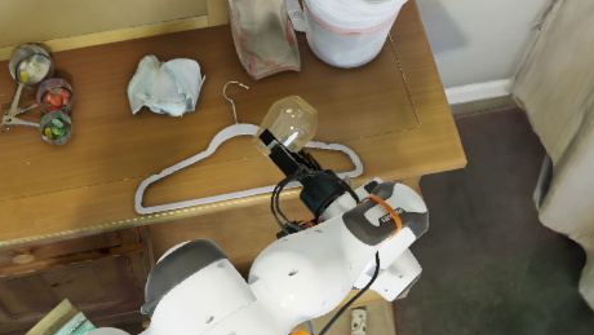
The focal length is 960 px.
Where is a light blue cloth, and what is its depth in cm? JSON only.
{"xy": [163, 93], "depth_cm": 189.5}
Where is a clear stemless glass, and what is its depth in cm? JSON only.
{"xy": [297, 119], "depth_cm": 162.8}
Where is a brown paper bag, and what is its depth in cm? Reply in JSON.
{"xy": [260, 1], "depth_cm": 172.1}
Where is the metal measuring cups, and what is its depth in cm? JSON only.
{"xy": [35, 52], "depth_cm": 195.0}
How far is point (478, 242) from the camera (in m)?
2.666
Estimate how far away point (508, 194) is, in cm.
272.9
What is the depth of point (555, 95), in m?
2.569
